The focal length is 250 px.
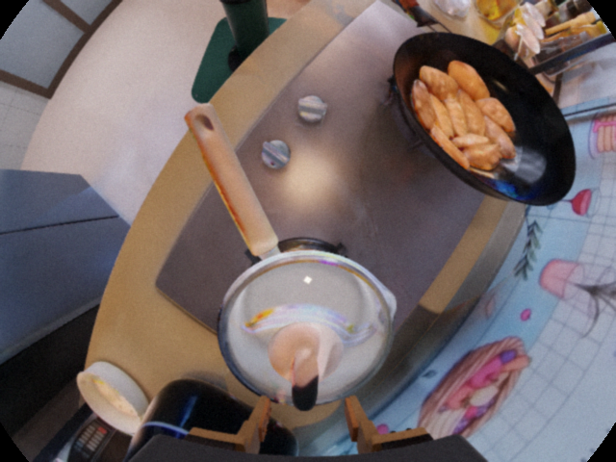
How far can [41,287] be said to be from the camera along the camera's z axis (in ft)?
1.337

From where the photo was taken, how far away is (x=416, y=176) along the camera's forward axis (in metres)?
0.381

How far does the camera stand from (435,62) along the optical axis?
300 mm

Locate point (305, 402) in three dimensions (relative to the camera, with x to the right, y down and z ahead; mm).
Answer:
(-2, 151, 184)

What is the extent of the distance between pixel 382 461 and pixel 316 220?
1.094 feet

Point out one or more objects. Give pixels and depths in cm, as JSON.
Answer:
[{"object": "golden-brown food", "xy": [446, 87], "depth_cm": 30.4}, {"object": "black wok", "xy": [525, 175], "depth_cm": 26.2}, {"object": "milk pan", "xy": [249, 219], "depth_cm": 22.3}, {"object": "glass pot lid", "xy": [279, 333], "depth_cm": 22.3}, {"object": "white bowl", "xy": [127, 416], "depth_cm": 40.1}]

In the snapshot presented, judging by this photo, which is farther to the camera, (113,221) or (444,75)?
(113,221)

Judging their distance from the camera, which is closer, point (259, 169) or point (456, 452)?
point (456, 452)

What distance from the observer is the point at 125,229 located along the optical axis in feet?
3.385

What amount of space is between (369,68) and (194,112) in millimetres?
314

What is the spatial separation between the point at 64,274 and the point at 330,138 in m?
0.875

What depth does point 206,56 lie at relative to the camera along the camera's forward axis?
85.4 centimetres

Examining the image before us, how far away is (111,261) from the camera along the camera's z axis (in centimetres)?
77.0

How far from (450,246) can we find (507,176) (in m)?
0.167

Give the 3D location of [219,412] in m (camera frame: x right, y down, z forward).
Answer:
(-0.148, 0.305, 0.324)

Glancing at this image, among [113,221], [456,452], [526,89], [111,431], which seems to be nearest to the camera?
[456,452]

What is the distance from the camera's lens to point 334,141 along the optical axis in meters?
0.367

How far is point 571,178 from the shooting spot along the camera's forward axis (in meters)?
0.191
